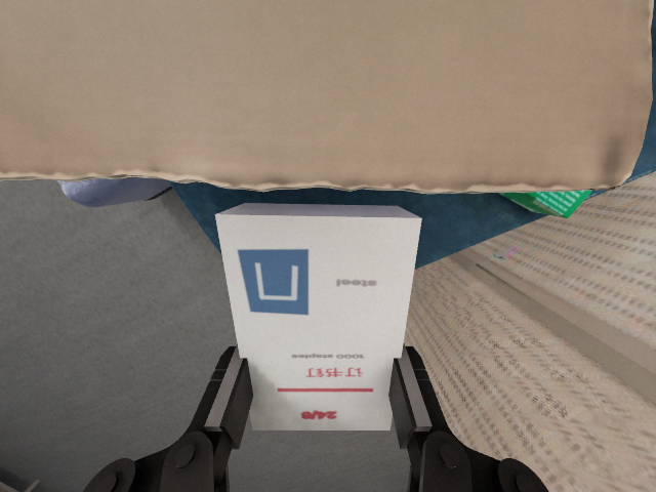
- depth reading for the spot at pixel (x=117, y=105) (mm): 55
- the spot at pixel (x=541, y=447) camera distance (mm): 370
- the spot at pixel (x=631, y=220)-the spot at pixel (x=378, y=333) closer to camera: spot at pixel (x=378, y=333)
- the spot at pixel (x=364, y=62) distance to camera (mm): 56
- the spot at pixel (x=290, y=215) depth from viewpoint (mm): 69
- dist the spot at pixel (x=541, y=447) to the spot at pixel (x=364, y=62) (mm): 629
